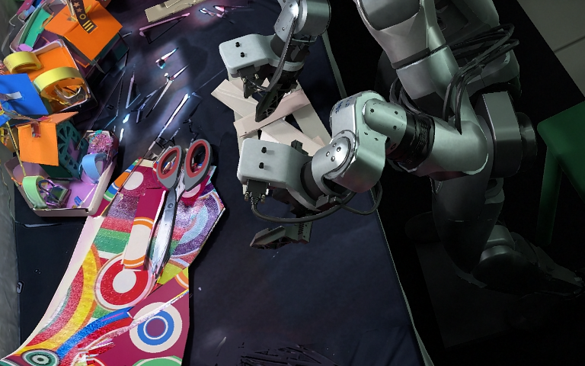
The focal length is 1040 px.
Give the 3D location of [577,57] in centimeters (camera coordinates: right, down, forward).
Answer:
(64.3, -28.2, 233.9)

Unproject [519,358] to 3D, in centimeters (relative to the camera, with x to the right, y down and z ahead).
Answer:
(44.2, 34.1, 201.6)

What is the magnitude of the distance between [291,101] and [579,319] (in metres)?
0.84

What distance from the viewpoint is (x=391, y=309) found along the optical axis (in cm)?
132.9

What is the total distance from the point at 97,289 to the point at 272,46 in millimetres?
416

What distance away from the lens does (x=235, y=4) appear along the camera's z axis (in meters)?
1.70

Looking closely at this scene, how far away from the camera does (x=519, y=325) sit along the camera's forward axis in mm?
2015

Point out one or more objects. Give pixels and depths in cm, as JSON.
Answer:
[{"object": "large patterned sheet", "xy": [142, 323], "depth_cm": 140.6}, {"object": "green stool", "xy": [564, 133], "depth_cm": 172.9}]

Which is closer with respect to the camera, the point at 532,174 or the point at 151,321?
the point at 151,321

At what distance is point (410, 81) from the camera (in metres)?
1.18

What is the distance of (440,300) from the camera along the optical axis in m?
2.11

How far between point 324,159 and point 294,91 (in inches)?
17.98

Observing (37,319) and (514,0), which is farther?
(514,0)

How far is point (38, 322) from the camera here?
1482 mm

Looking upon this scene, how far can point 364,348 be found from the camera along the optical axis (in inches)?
51.66

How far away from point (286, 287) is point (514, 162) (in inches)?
14.96

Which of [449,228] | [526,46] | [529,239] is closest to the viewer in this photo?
[449,228]

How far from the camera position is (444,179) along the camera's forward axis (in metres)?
1.21
